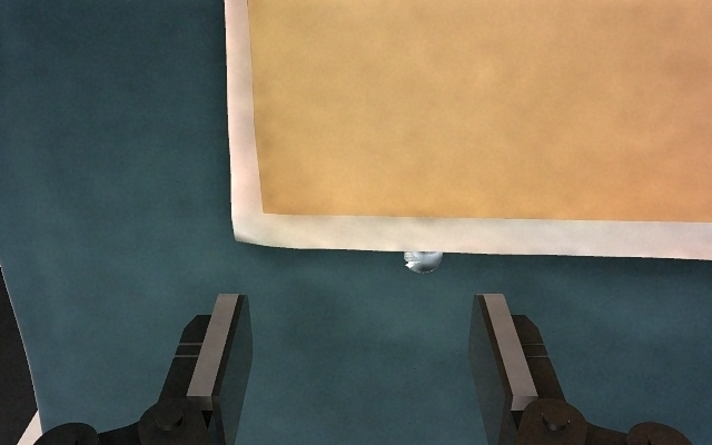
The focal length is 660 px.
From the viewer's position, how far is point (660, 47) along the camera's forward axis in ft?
0.493

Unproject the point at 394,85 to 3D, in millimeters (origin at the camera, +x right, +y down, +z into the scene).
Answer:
(9, -32, 155)

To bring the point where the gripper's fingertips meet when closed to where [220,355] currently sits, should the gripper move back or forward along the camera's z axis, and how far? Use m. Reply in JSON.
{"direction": "back", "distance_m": 0.025}

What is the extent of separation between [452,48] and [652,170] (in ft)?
0.197

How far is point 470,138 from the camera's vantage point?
16.1cm

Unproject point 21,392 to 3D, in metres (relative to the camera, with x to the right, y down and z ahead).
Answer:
(-0.245, 0.125, 0.484)

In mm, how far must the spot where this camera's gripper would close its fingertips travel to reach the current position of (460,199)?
41

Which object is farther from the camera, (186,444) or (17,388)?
(17,388)

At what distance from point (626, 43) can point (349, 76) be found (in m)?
0.063

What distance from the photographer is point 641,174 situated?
0.165m

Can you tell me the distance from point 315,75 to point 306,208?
3.5 cm

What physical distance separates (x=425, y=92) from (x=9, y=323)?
1.317ft

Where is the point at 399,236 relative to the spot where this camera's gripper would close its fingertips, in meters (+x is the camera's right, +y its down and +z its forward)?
(0.010, -0.023, 0.007)

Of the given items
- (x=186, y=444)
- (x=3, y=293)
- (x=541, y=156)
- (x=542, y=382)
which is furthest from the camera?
(x=3, y=293)

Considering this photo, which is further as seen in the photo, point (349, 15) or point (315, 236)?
point (315, 236)

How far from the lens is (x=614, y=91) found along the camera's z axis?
0.509ft

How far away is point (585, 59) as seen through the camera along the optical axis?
0.152 m

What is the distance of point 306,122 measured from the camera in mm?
160

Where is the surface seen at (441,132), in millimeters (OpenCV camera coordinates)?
(21, -22, 160)

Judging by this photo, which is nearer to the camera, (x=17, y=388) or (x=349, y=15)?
(x=349, y=15)

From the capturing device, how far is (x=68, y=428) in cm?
12.5

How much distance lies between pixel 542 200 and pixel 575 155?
0.014 metres

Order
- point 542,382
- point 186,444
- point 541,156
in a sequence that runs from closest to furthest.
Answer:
point 186,444 → point 542,382 → point 541,156

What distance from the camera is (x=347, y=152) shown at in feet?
0.536

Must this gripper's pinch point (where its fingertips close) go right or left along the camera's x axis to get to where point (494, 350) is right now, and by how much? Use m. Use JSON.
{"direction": "right", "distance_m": 0.029}

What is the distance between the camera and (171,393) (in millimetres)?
140
